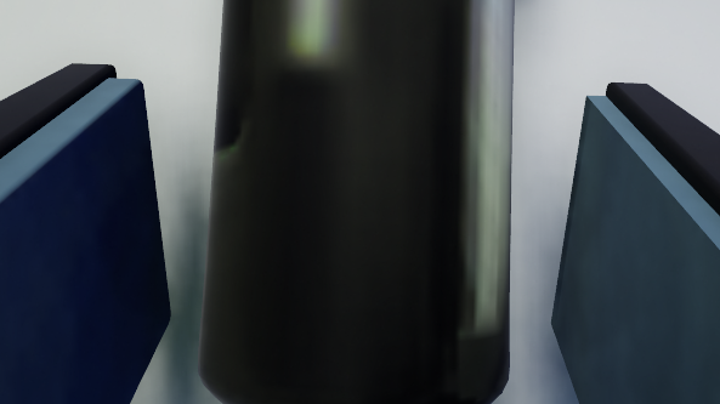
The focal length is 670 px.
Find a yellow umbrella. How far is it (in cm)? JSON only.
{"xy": [363, 176], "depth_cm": 5.8}
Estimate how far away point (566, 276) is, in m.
0.07
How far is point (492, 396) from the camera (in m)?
0.06
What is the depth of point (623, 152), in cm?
5.7
